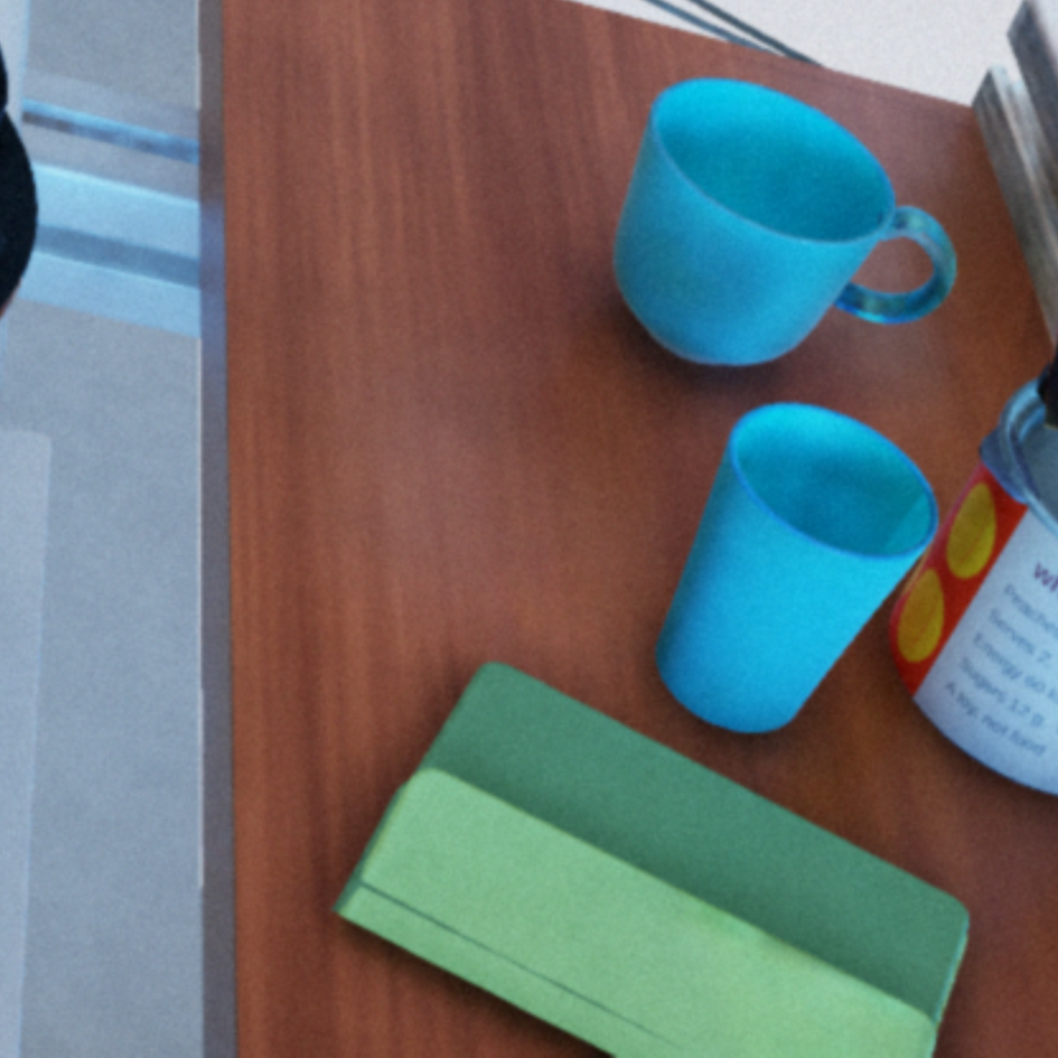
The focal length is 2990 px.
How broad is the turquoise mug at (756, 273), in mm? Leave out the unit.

72

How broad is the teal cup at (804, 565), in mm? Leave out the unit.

36

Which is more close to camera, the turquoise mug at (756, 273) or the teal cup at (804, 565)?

teal cup

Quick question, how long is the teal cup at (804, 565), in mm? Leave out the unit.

62

